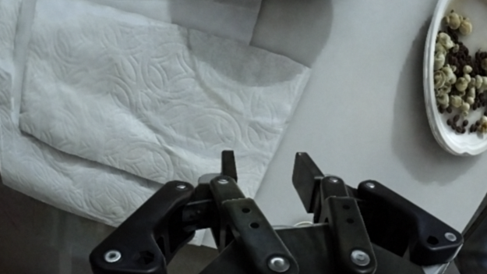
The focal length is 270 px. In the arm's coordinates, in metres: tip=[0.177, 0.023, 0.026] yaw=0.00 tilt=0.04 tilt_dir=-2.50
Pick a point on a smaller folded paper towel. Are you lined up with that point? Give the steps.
Smaller folded paper towel: pixel (156, 80)
Going straight down, the gripper lands at: (250, 121)
Offset right in the image ≈ -0.087 m
Offset up in the image ≈ 0.037 m
Image right, in the arm's axes = (cos(yaw), sin(yaw)) = (cos(0.00), sin(0.00)) = (1.000, 0.000)
Image up, in the arm's axes = (-sin(yaw), cos(yaw)) = (0.000, 1.000)
Move = offset right × image right + offset up × image up = -0.087 × (1.000, 0.000) + 0.037 × (0.000, 1.000) = (-0.087, 0.037) m
Target = tip + move = (0.177, 0.023) + (-0.087, 0.037) = (0.090, 0.060) m
Distance to move = √((-0.087)² + 0.037²) = 0.095 m
Lined up (within 0.02 m)? 0.095 ≥ 0.02, so no
